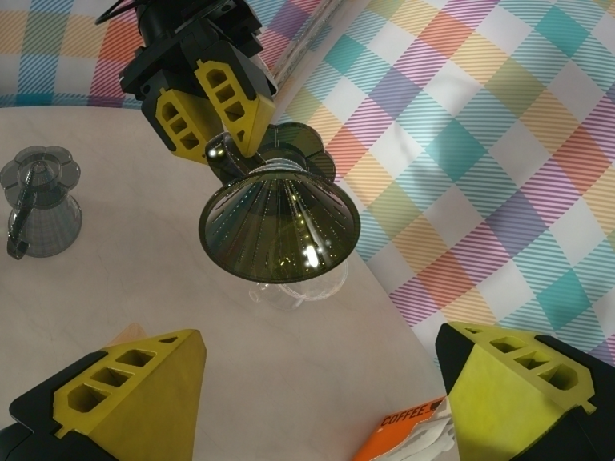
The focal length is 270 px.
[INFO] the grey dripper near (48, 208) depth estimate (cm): 17.3
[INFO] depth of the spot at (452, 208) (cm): 45.4
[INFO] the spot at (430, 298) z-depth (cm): 49.4
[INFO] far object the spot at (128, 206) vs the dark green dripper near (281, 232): spot at (128, 206)
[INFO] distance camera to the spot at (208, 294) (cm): 31.7
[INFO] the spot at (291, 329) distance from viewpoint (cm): 35.6
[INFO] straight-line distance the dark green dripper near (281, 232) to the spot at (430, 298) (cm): 40.3
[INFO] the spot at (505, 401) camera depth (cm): 4.7
